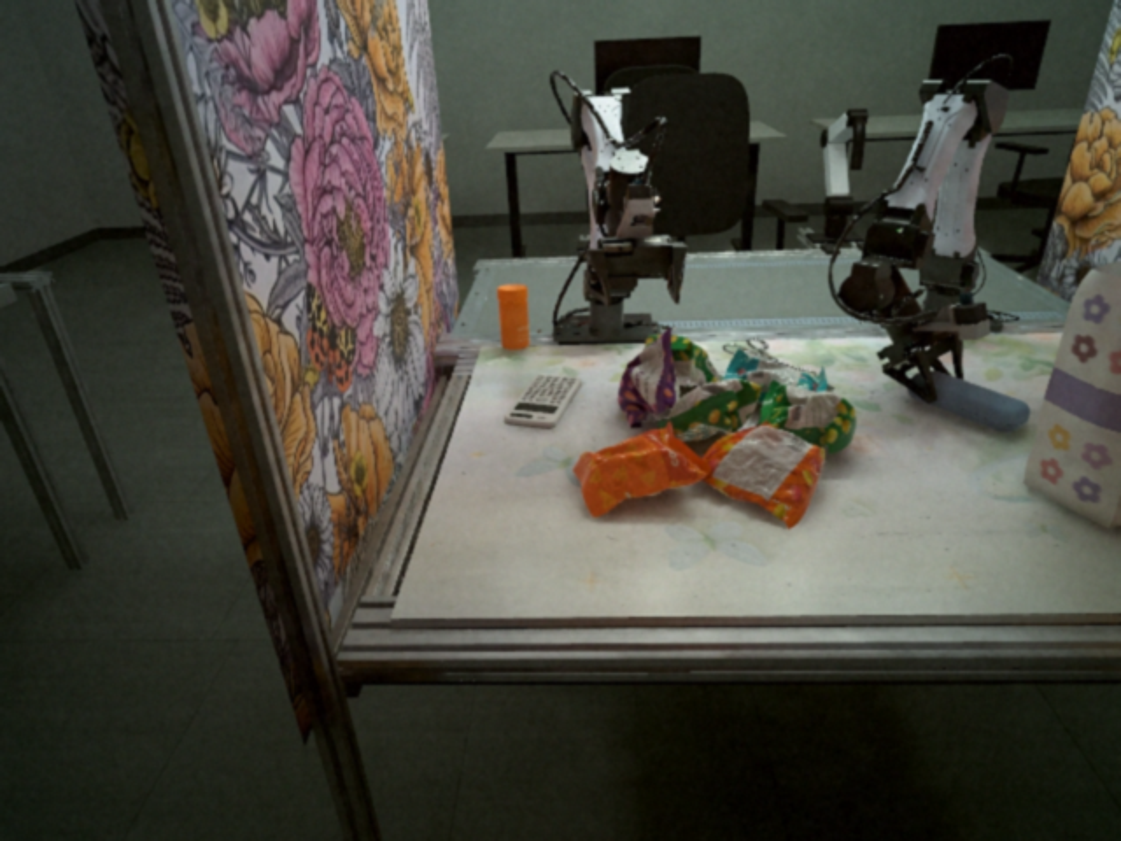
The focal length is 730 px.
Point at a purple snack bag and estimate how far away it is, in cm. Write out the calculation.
Location: (654, 379)
Edge pixels: (620, 383), (676, 374)
Apparent span = √((676 − 620)² + (383 − 374)²) = 57 px
Real span ≈ 8.3 cm
Distance = focal length × real span / apparent span = 730 × 8.3 / 57 = 106.3 cm
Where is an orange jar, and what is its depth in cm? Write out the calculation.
Location: (515, 333)
Edge pixels: (514, 301), (514, 349)
Apparent span = 349 − 301 = 48 px
Real span ≈ 8.7 cm
Distance = focal length × real span / apparent span = 730 × 8.7 / 48 = 132.3 cm
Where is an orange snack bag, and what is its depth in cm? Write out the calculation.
Location: (608, 477)
Edge pixels: (581, 488), (691, 449)
Apparent span = √((691 − 581)² + (488 − 449)²) = 117 px
Real span ≈ 14.6 cm
Distance = focal length × real span / apparent span = 730 × 14.6 / 117 = 91.1 cm
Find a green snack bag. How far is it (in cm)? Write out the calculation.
Location: (708, 416)
Edge pixels: (708, 383), (717, 432)
Apparent span = √((717 − 708)² + (432 − 383)²) = 50 px
Real span ≈ 6.5 cm
Distance = focal length × real span / apparent span = 730 × 6.5 / 50 = 94.9 cm
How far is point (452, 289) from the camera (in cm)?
156.4
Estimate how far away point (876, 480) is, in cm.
91.1
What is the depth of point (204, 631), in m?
1.807
